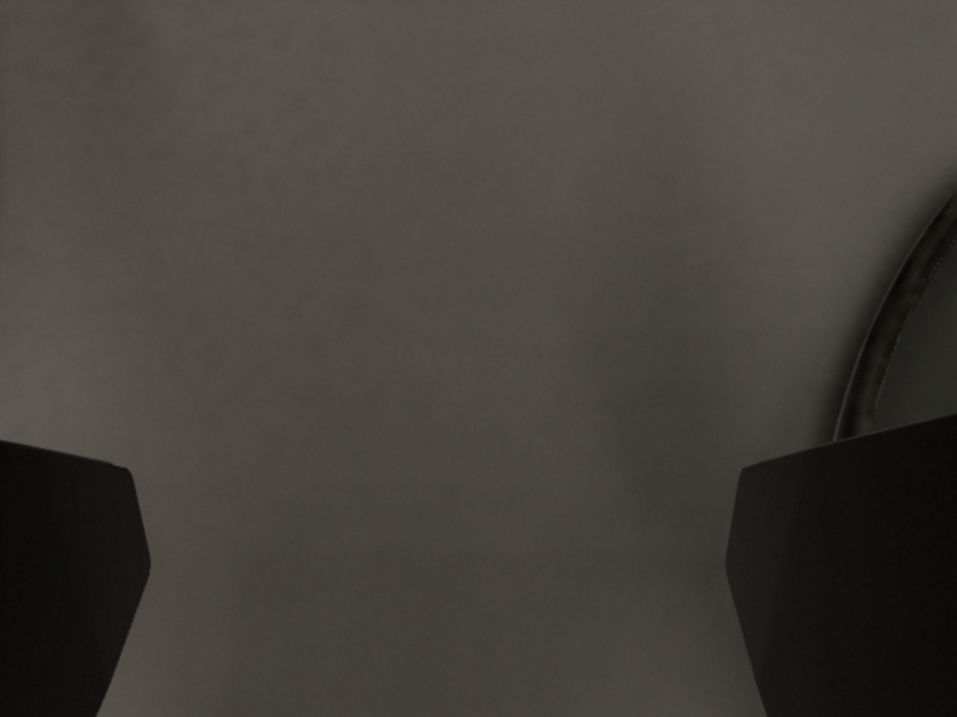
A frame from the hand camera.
sideways alignment to the spot at column 687, row 604: 4 cm to the right
lateral correction for the spot at column 48, row 272: 7 cm to the left
TCP to the spot at column 687, row 604 along tool axis: 5 cm
end effector approach offset of the spot at column 48, row 272: 10 cm
the spot at column 441, row 324 depth: 19 cm
